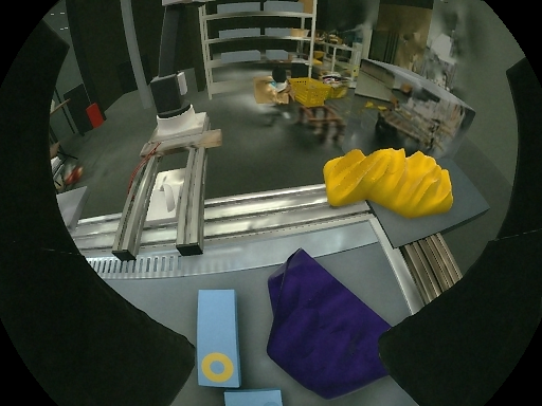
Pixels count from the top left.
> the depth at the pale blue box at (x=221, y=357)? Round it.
16cm
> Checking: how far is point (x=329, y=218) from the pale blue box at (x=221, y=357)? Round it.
24cm
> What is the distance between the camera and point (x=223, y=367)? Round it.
15cm
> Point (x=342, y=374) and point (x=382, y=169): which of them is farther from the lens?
point (x=382, y=169)
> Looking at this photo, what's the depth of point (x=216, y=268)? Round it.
24cm
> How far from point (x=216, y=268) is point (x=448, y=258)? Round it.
37cm
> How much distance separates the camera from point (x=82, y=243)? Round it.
25cm
